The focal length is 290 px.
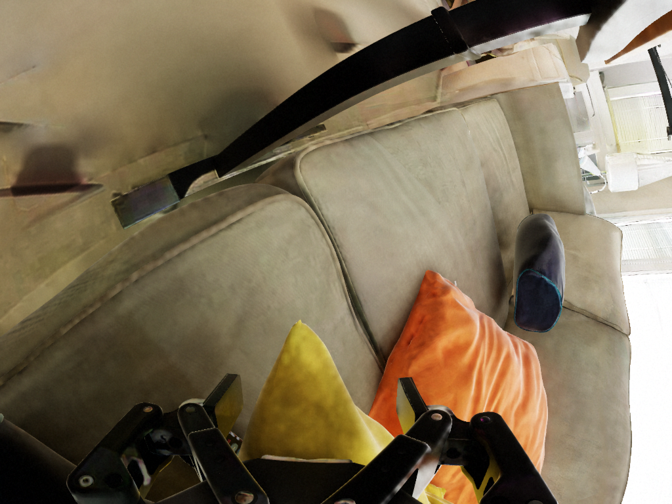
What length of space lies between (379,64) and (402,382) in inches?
12.45

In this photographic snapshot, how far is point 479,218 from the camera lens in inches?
23.08

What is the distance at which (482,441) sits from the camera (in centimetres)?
8.1

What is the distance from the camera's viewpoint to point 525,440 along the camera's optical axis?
323mm

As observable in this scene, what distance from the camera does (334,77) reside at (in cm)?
33.1

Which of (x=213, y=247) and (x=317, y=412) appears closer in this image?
(x=317, y=412)

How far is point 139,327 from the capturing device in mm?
196

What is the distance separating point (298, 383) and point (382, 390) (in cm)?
27.4

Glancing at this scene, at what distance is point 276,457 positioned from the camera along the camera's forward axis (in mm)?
80

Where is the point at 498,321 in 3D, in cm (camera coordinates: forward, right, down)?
(64.3, 40.5, 17.3)

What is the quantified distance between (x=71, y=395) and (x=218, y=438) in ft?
0.621

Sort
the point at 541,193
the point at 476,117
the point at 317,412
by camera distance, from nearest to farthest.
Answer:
the point at 317,412 → the point at 476,117 → the point at 541,193

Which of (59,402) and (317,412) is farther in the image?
(59,402)

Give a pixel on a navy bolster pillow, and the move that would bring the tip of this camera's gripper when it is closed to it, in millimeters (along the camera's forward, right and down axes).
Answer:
[541, 269], offset (355, 438, -39)

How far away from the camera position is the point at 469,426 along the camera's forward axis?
9.2 centimetres

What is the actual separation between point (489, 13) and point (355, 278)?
1.062 ft

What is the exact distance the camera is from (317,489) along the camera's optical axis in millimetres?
65

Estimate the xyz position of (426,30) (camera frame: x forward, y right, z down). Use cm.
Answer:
(23.1, 9.2, -22.6)
